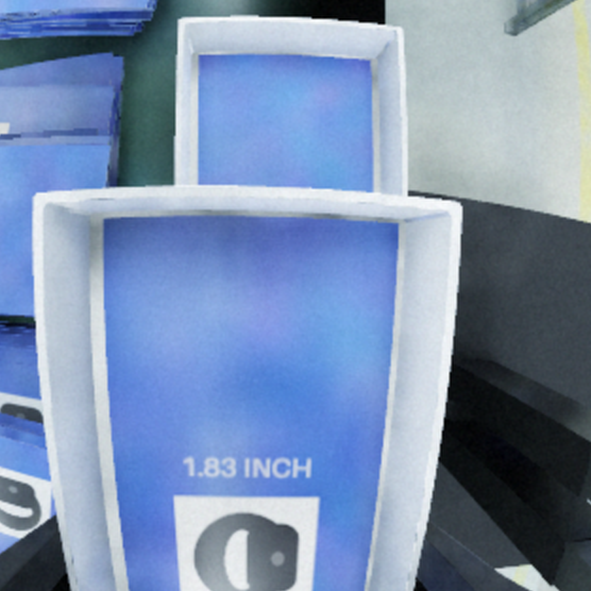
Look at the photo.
Operator: Depth-wise, the blue card at (x=303, y=388) or the spot at (x=44, y=401): which comes first?
Robot: The spot at (x=44, y=401)
Operator: 4.2 centimeters: is the white tray at (x=68, y=348) farther than that from the camera? Write 1 for yes and 0 for no.
Robot: 1
Operator: Checking: how far is the blue card at (x=303, y=388) from the white tray at (x=68, y=348)? Measure in centimeters.
Robot: 4.8 centimeters
Operator: Estimate the camera's range to the spot at (x=410, y=176). Measure in centimeters.
Robot: 93.7 centimeters
Operator: If you stretched a string from the spot at (x=235, y=480) straight to the spot at (x=221, y=488), how long would it be? Measure in centimeters.
Robot: 0.4 centimeters
Operator: The spot at (x=235, y=480) is how far from the camera? Measure in centimeters.
Robot: 10.4 centimeters
Operator: Could you tell me how far apart the spot at (x=180, y=512) and the spot at (x=57, y=372) really are? Measure in centimeters.
Robot: 4.6 centimeters
Operator: Distance of the spot at (x=180, y=512) from the lens? Measure in centimeters.
Robot: 10.4 centimeters
